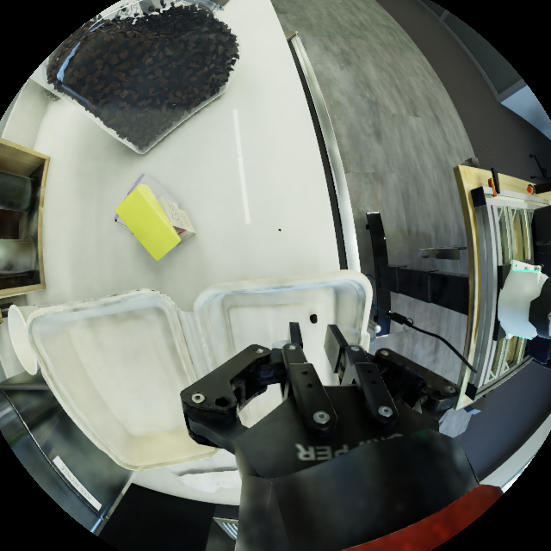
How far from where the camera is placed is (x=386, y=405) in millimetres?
67

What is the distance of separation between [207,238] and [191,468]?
37.2 cm

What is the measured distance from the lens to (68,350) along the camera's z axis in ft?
0.440

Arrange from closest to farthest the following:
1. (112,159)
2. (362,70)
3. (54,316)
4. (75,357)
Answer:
(54,316), (75,357), (112,159), (362,70)

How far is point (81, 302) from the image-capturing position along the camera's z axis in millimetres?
116

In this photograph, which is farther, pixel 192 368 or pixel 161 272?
pixel 161 272

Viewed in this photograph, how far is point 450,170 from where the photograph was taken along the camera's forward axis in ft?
3.346

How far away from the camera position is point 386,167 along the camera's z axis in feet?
3.401

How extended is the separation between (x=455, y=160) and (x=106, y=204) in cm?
183.5

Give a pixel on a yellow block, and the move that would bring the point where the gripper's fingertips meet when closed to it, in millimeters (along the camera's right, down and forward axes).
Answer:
[139, 213], offset (-135, -96, -23)

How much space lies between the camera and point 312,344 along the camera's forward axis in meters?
0.208

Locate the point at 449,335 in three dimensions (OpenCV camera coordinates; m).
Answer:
(1.179, 0.404, 1.104)

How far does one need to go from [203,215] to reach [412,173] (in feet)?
4.388

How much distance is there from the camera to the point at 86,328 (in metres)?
0.150

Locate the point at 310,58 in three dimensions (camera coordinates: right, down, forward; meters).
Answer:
(0.245, -1.524, 0.977)

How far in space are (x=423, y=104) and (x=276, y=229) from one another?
5.881 feet

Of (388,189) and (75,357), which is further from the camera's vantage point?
(388,189)

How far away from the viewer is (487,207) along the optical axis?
28.2 cm
